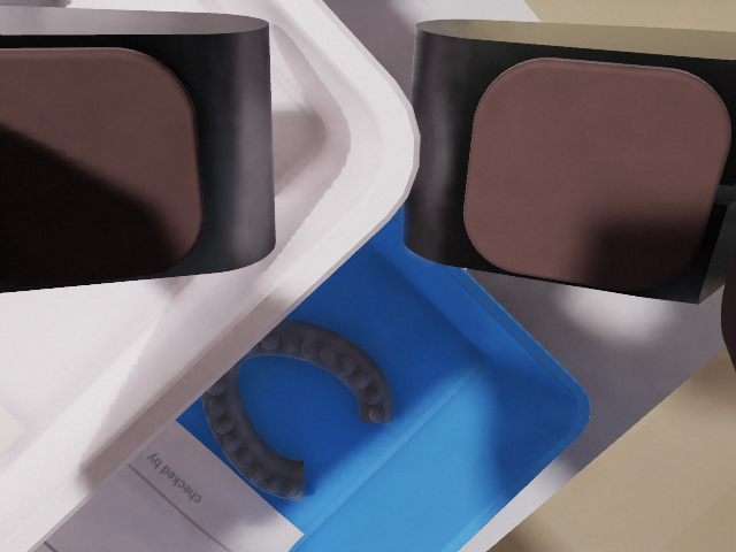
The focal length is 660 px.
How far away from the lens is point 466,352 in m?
0.291

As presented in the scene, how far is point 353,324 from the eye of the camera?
288 millimetres

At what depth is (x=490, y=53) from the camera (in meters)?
0.086

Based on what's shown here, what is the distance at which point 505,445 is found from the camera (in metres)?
0.245

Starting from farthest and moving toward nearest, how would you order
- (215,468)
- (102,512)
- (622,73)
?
(215,468), (102,512), (622,73)

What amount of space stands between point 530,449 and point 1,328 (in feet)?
0.561

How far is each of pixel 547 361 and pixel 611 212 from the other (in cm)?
14.3

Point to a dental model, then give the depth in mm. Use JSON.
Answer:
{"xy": [229, 432], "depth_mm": 282}

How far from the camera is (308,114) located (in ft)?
0.500

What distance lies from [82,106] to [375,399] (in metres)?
0.214

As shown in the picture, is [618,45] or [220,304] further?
[220,304]

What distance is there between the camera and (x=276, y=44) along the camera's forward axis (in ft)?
0.368

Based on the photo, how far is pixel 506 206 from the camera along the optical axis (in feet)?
0.301

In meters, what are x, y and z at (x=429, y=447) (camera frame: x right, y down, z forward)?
(0.026, 0.072, 0.278)

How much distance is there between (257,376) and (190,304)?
158mm

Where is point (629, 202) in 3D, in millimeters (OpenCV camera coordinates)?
(34, -10, 87)

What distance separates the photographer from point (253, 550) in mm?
294

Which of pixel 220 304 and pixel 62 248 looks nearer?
pixel 62 248
